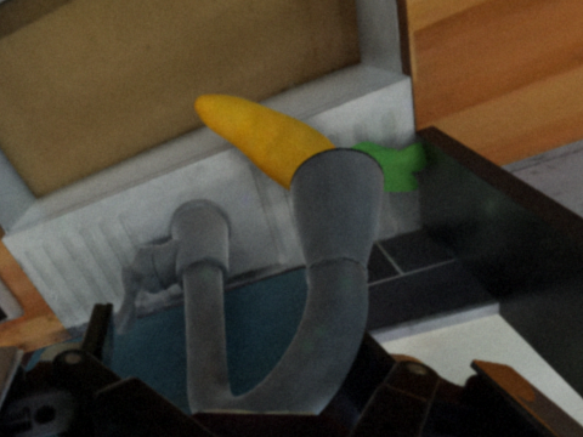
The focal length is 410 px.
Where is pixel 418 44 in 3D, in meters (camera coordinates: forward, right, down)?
(0.312, 0.068, -0.103)

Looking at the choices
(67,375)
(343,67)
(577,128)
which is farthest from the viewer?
(343,67)

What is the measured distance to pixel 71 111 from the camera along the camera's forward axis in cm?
35.0

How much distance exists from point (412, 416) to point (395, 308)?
0.672 ft

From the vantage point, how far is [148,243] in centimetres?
32.4

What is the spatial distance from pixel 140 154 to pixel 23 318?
195mm

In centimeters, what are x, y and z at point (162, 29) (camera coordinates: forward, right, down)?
(34.3, -10.8, -15.0)

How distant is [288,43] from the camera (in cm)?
38.4

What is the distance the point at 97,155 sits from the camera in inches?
14.87

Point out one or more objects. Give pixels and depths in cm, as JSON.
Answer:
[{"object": "toy carrot", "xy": [287, 146], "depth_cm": 28.5}, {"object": "gray faucet", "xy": [346, 205], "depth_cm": 16.7}]

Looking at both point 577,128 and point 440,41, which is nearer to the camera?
point 440,41

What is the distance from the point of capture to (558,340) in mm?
244

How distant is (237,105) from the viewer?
11.04 inches

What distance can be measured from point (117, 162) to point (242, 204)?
15.0cm

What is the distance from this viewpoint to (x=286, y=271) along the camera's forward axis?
364 millimetres

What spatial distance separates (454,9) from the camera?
309 millimetres

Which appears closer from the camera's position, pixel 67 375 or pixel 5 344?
pixel 67 375

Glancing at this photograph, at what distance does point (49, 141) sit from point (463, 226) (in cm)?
34.1
